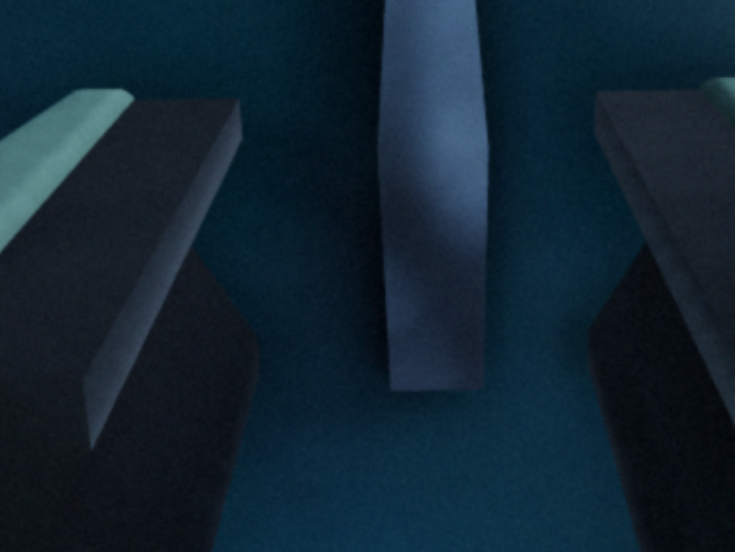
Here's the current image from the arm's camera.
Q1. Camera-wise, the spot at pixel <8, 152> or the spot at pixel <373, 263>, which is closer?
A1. the spot at pixel <8, 152>

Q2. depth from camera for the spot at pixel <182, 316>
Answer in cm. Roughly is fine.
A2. 9 cm

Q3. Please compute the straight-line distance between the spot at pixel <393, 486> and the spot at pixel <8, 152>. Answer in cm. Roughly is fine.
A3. 6 cm

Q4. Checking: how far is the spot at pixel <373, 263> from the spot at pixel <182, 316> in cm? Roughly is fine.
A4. 3 cm

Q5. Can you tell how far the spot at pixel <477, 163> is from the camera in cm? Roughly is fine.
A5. 11 cm

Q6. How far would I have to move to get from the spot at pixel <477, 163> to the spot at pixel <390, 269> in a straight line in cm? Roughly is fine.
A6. 1 cm

